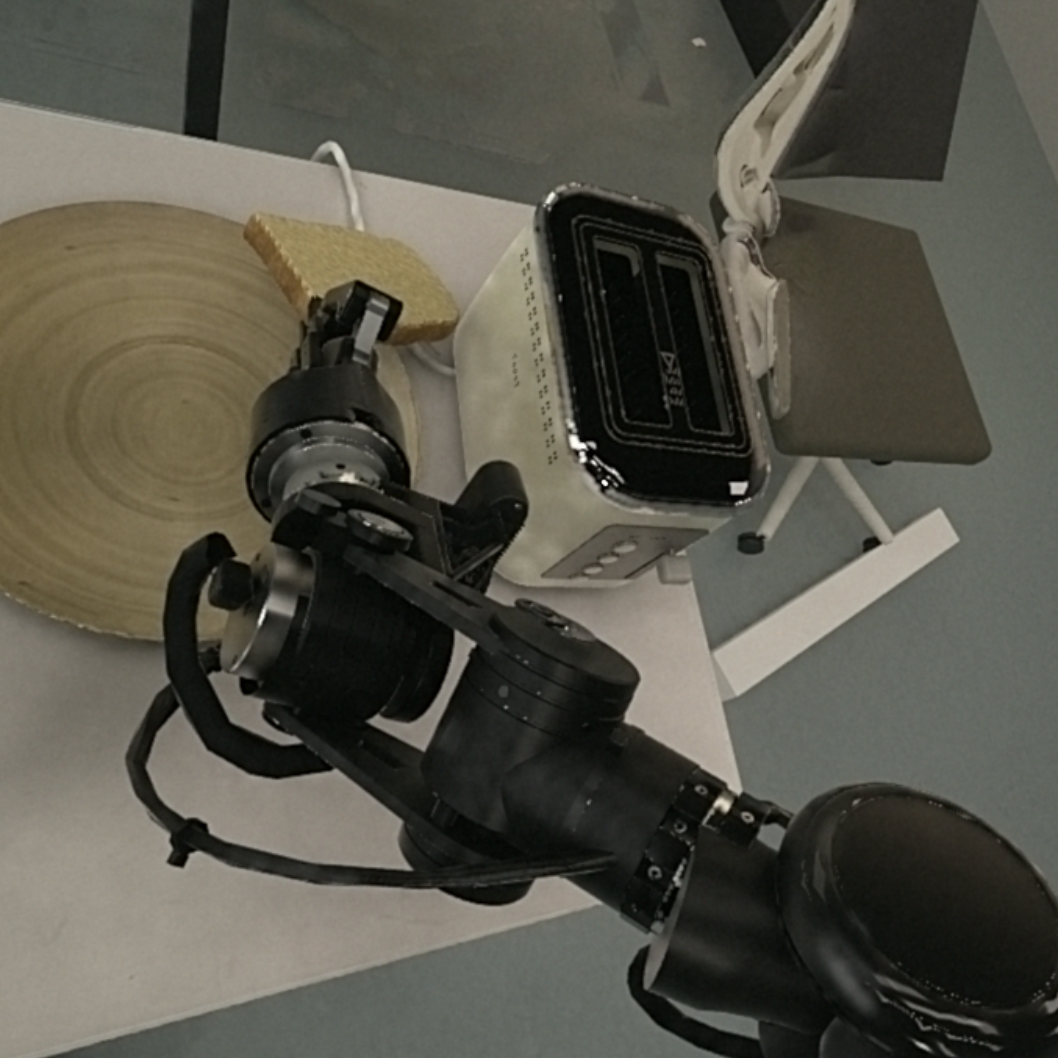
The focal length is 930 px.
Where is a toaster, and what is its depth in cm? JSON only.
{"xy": [633, 466], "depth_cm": 55.4}
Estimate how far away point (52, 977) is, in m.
0.466
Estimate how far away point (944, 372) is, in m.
1.588
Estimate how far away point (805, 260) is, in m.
1.499
